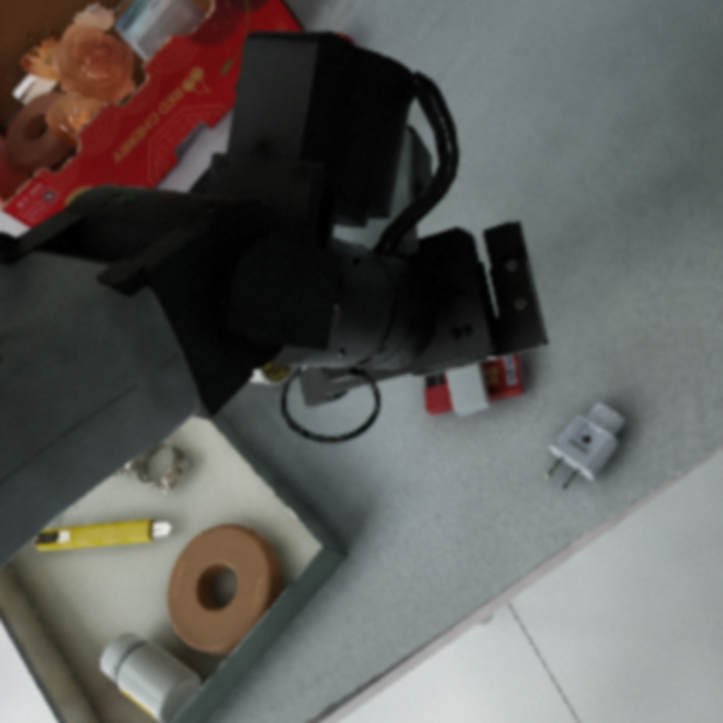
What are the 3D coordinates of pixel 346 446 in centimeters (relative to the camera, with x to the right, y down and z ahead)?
(-1.0, 6.2, 60.5)

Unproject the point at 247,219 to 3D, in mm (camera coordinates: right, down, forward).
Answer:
(-36, -45, 272)

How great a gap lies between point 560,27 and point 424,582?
439 millimetres

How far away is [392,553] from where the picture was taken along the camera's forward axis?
0.56 metres

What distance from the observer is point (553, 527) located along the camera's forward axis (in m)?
0.51

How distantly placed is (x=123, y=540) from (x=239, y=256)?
436 mm

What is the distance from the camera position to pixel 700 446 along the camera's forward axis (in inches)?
19.21

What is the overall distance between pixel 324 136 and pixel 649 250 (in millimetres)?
310

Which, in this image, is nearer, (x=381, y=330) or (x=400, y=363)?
(x=381, y=330)

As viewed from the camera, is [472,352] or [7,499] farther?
[472,352]

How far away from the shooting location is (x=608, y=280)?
55.7 centimetres

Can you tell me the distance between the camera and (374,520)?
22.51 inches

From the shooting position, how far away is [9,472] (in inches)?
8.86

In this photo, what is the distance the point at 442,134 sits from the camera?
34.5cm

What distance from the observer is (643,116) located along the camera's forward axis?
59.2cm

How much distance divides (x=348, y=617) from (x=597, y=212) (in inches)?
12.87

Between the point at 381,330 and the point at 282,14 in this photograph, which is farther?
the point at 282,14
